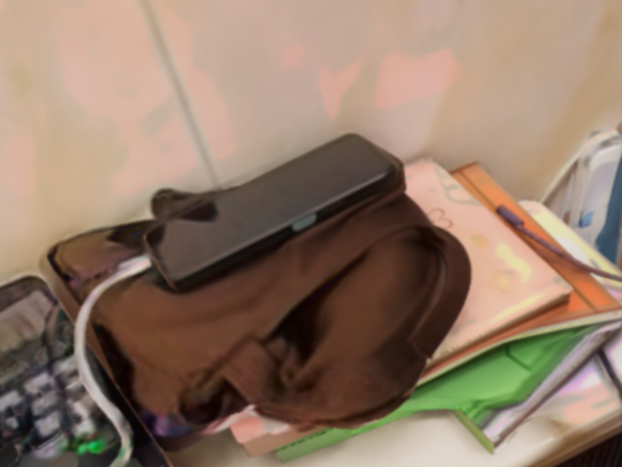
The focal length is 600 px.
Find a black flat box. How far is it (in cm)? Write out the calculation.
Location: (279, 205)
Edge pixels: (160, 269), (392, 155)
Apparent span = √((392 − 160)² + (269 − 155)²) = 258 px
Physical span ≈ 17.0 cm
Depth = focal length × physical span / apparent span = 600 × 17.0 / 258 = 39.5 cm
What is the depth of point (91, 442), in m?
0.318
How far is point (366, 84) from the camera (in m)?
0.430
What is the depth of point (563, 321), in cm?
38.9
